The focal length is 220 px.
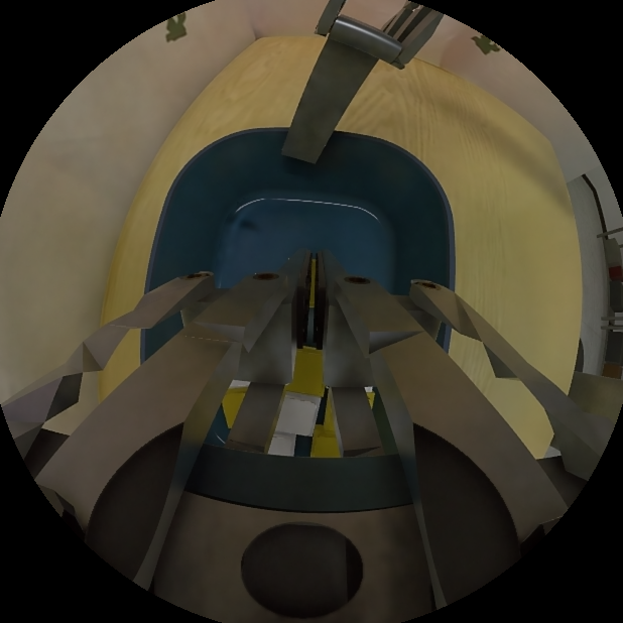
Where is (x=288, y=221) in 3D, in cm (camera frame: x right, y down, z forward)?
(-1.7, -6.6, 15.4)

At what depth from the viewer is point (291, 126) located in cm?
8.8

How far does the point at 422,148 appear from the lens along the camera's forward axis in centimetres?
15.9

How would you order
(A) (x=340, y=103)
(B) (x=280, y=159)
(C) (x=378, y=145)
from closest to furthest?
1. (A) (x=340, y=103)
2. (C) (x=378, y=145)
3. (B) (x=280, y=159)

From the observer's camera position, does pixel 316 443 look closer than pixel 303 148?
No

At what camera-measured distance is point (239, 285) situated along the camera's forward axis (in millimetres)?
42

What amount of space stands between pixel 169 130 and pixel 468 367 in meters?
0.387

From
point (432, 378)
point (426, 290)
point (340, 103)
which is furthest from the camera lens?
point (340, 103)

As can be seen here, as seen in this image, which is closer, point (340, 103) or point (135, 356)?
point (340, 103)

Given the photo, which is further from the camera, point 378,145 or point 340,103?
point 378,145

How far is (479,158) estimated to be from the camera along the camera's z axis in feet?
0.522

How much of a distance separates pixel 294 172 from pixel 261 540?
0.546ft

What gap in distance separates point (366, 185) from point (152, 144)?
224 mm

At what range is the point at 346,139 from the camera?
0.333 ft

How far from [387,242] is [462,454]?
0.522ft

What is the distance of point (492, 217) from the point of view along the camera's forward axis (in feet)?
0.517

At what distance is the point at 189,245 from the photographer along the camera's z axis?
122mm

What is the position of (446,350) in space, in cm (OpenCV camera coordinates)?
(6.7, 1.9, 9.6)

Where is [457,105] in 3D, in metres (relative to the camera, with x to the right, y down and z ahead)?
(0.196, -0.277, 0.161)

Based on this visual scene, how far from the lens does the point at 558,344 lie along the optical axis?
0.507 feet

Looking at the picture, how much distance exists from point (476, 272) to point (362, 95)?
8.80 inches

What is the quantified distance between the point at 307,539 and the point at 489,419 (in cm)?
1.8

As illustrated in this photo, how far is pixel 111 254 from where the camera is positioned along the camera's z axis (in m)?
0.154
